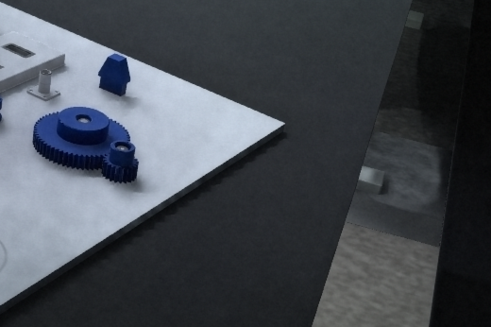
Q: Any idea how wide the small blue gear at pixel (118, 166) is? Answer in centimeters.
A: 2 cm
Q: Estimate the distance from the camera to the large blue gear at pixel (71, 138).
Options: 47 cm | 74 cm
A: 74 cm
